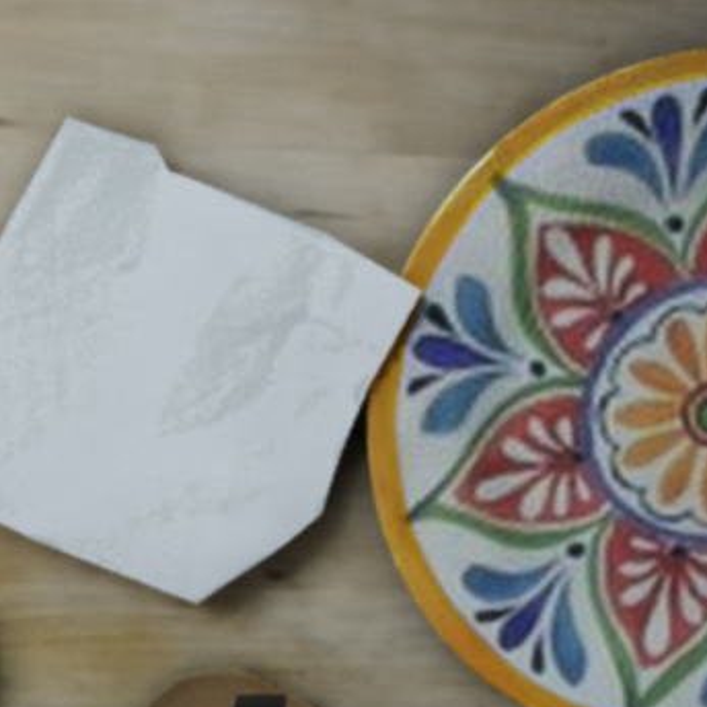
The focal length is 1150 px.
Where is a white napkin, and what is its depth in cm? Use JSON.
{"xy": [165, 340], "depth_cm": 41.4}
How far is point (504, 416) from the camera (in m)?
0.434
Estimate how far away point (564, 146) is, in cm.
40.8
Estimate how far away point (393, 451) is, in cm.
42.5
